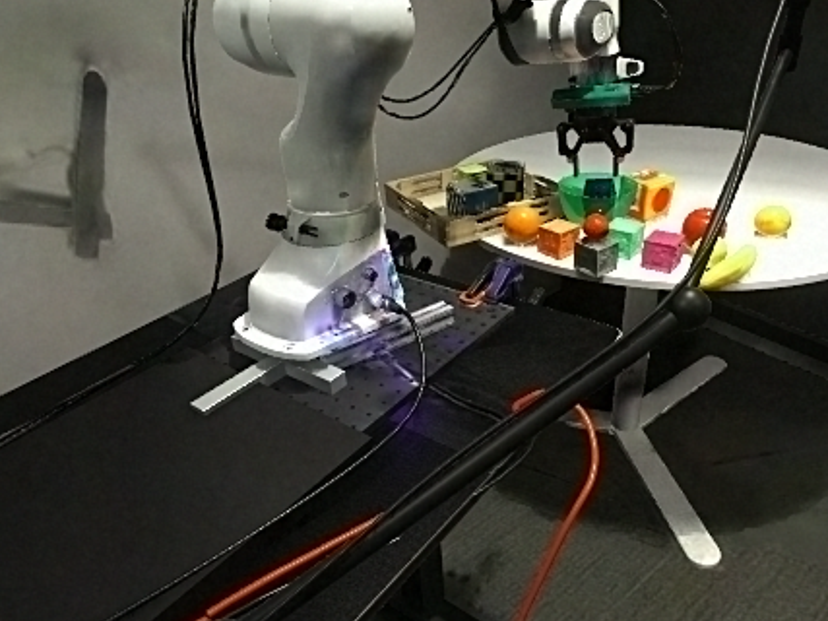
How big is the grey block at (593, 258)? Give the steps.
Physical size ≈ 7.6 cm
Opposite edges: (573, 258), (618, 258)
Size in the image = 618 - 573 = 45 px
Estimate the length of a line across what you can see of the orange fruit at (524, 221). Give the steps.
Physical size ≈ 6.9 cm
Opposite edges: (508, 238), (535, 211)
Size in the image = √((535 - 508)² + (238 - 211)²) = 38 px
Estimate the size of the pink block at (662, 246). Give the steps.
Physical size ≈ 7.1 cm
Opposite edges: (659, 271), (665, 231)
Size in the image = √((665 - 659)² + (271 - 231)²) = 40 px
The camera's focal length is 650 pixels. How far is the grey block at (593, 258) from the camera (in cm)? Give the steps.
Distance = focal length × physical size / size in the image = 650 × 7.6 / 45 = 109.8 cm
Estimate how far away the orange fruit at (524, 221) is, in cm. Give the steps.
Distance = focal length × physical size / size in the image = 650 × 6.9 / 38 = 118.0 cm
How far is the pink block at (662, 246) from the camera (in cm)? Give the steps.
Distance = focal length × physical size / size in the image = 650 × 7.1 / 40 = 115.4 cm
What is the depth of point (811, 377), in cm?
203.1
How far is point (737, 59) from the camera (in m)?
1.870
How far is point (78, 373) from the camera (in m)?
0.856
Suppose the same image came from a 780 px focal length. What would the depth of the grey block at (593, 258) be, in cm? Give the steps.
Distance = focal length × physical size / size in the image = 780 × 7.6 / 45 = 131.7 cm
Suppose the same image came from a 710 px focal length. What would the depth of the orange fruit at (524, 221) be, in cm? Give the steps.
Distance = focal length × physical size / size in the image = 710 × 6.9 / 38 = 128.9 cm
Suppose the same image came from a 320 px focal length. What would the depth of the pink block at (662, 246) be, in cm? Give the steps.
Distance = focal length × physical size / size in the image = 320 × 7.1 / 40 = 56.8 cm
